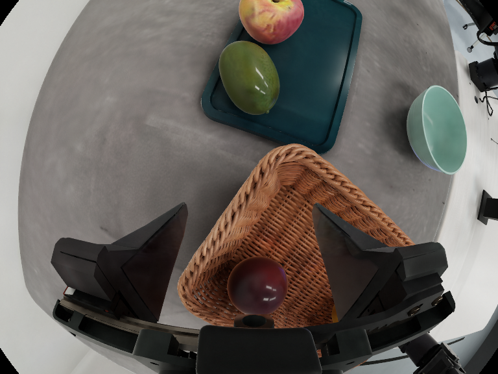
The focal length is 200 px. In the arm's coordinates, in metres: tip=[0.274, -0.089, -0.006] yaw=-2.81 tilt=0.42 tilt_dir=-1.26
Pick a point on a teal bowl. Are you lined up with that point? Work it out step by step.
Teal bowl: at (449, 141)
Going straight down, the gripper lands at: (249, 203)
Offset right in the image ≈ 0.309 m
Offset up in the image ≈ 0.082 m
Image right, in the arm's axes = (cos(yaw), sin(yaw)) = (cos(-2.81), sin(-2.81)) = (-0.946, -0.326)
Image up, in the arm's axes = (-sin(yaw), cos(yaw)) = (0.326, -0.946)
Move = offset right × image right + offset up × image up = 0.309 × (-0.946, -0.326) + 0.082 × (0.326, -0.946) = (-0.266, -0.178) m
New position = tip + move = (0.274, -0.089) + (-0.266, -0.178) = (0.008, -0.267) m
Length of the move = √((-0.266)² + (-0.178)²) = 0.320 m
Lined up (within 0.02 m)? 0.320 ≥ 0.02, so no
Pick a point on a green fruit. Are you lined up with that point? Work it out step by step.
Green fruit: at (240, 77)
Going straight down, the gripper lands at: (249, 203)
Offset right in the image ≈ -0.009 m
Offset up in the image ≈ 0.112 m
Image right, in the arm's axes = (cos(yaw), sin(yaw)) = (cos(-2.81), sin(-2.81)) = (-0.946, -0.326)
Image up, in the arm's axes = (-sin(yaw), cos(yaw)) = (0.326, -0.946)
Move = offset right × image right + offset up × image up = -0.009 × (-0.946, -0.326) + 0.112 × (0.326, -0.946) = (0.045, -0.103) m
New position = tip + move = (0.274, -0.089) + (0.045, -0.103) = (0.319, -0.192) m
Length of the move = √(0.045² + (-0.103)²) = 0.112 m
Lined up (within 0.02 m)? 0.112 ≥ 0.02, so no
